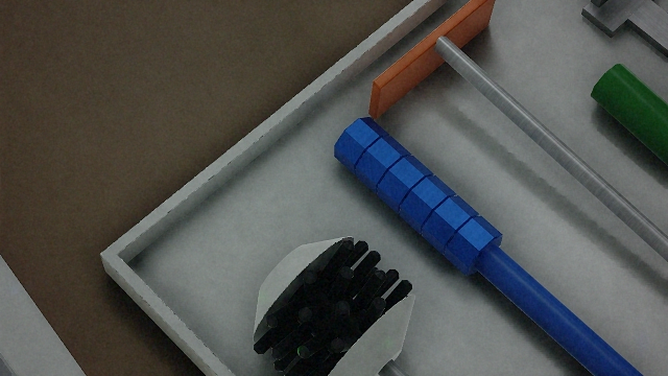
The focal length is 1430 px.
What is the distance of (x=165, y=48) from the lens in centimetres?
49.8

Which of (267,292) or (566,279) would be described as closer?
(267,292)

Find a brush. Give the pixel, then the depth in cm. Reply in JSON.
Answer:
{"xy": [295, 296], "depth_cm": 41.7}

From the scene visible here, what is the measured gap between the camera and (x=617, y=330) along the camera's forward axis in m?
0.45

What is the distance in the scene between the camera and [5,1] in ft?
1.66

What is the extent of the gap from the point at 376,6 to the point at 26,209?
0.14 m

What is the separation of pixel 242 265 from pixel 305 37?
3.62 inches

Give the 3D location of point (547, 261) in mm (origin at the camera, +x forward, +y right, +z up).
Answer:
(456, 68, -23)

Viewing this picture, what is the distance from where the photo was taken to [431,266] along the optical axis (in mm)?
455

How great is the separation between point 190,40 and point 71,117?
0.05 m

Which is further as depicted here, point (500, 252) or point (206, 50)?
point (206, 50)

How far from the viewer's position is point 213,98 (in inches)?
19.25

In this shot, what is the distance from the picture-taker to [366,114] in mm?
481

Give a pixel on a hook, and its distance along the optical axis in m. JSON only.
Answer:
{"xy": [646, 106], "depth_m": 0.465}

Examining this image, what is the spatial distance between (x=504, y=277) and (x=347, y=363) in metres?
0.07

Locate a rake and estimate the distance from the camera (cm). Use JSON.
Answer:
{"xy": [469, 20], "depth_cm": 47.7}

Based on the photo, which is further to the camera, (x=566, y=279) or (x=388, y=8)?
(x=388, y=8)

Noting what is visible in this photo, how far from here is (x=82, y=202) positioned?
470 mm

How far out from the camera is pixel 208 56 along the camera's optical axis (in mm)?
497

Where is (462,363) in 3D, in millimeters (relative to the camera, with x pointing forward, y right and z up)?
(440, 40, -54)

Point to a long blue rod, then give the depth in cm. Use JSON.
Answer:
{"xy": [457, 222], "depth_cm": 44.4}
